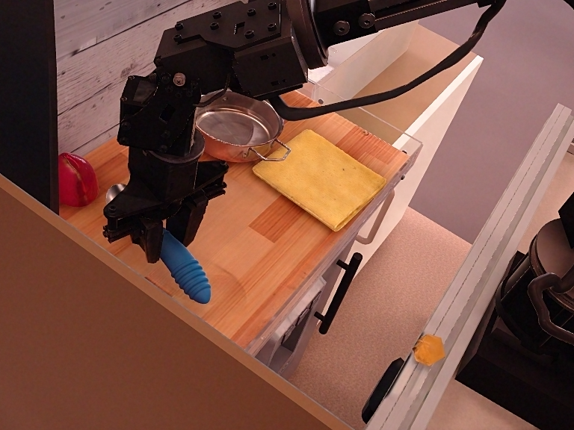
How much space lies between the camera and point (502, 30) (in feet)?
7.048

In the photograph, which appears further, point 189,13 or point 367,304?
point 367,304

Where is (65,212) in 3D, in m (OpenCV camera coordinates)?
(-0.194, -0.002, 0.554)

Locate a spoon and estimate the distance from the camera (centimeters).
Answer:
[178, 259], 47.0 centimeters

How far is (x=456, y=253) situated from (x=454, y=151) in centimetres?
35.9

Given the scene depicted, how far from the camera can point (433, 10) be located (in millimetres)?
331

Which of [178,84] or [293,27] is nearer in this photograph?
[293,27]

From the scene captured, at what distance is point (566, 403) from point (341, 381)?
58.7cm

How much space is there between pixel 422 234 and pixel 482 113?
566 mm

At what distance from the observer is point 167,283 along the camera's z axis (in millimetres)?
527

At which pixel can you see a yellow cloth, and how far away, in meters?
(328,171), 0.655 meters

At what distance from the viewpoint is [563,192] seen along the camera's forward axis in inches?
32.10

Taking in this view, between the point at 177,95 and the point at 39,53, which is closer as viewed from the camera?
the point at 177,95

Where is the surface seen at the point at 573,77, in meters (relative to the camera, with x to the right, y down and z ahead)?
(0.921, -0.443, 2.029)

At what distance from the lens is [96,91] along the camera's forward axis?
0.567 metres

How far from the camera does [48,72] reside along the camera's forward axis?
433 mm

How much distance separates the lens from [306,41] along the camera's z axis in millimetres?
328

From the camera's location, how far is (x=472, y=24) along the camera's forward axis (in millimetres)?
2130

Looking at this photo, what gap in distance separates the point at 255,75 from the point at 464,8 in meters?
2.078
